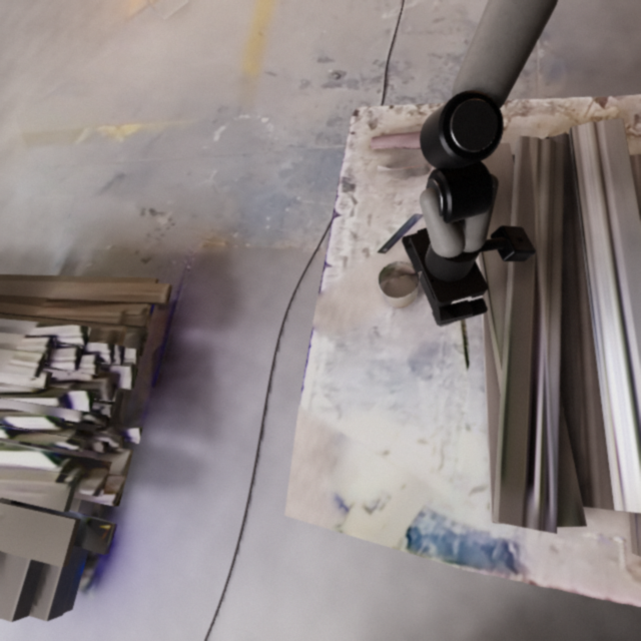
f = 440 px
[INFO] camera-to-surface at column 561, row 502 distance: 56 centimeters
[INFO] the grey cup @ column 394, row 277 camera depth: 75 centimeters
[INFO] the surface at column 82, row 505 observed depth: 146 centimeters
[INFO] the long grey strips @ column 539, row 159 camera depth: 70 centimeters
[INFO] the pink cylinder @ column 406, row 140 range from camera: 81 centimeters
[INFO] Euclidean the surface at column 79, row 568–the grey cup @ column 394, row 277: 149 centimeters
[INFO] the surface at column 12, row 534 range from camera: 133 centimeters
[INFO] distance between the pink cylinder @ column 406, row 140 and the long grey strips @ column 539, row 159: 23 centimeters
